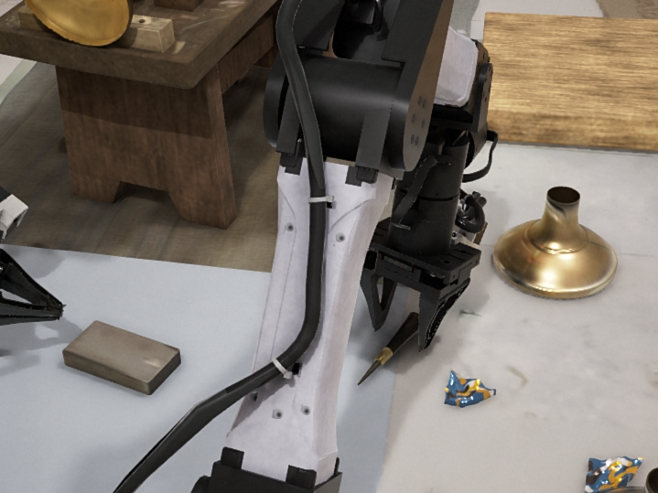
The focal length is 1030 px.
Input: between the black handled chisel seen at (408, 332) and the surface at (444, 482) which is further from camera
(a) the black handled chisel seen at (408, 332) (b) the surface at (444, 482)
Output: a
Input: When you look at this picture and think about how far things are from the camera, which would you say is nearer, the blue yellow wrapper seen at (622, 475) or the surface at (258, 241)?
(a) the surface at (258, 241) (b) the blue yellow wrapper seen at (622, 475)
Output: b
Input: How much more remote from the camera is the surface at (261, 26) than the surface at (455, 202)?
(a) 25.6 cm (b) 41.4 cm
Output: b
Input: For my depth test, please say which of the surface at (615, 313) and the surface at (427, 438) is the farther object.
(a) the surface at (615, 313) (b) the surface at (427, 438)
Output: a
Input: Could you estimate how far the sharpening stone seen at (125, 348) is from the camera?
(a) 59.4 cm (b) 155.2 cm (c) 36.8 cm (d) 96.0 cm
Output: d
